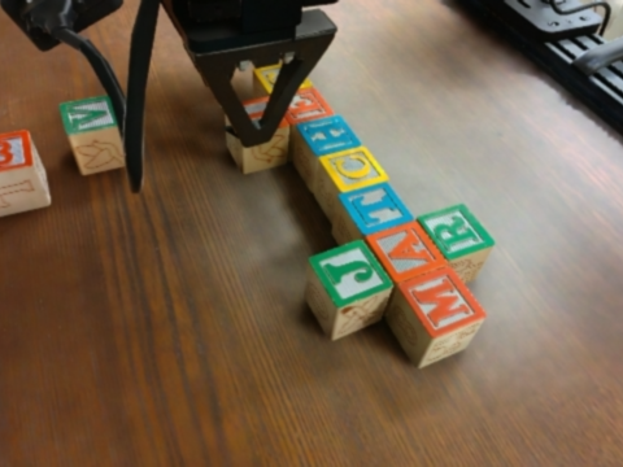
Input: Distance of the wooden block at 16,179 relative to the letter block at 349,222? Round it.
Output: It comes to 17 cm.
Input: Distance of point 210,269 relative to point 513,466? Round it.
Output: It comes to 17 cm.
Input: Distance of point 275,228 relative to point 161,87? Round it.
Output: It comes to 15 cm.
Input: Distance of point 94,279 relative to point 214,136? Round it.
Output: It comes to 12 cm.
Input: I'd like the distance from the camera to point 161,87. Round it.
Output: About 36 cm.
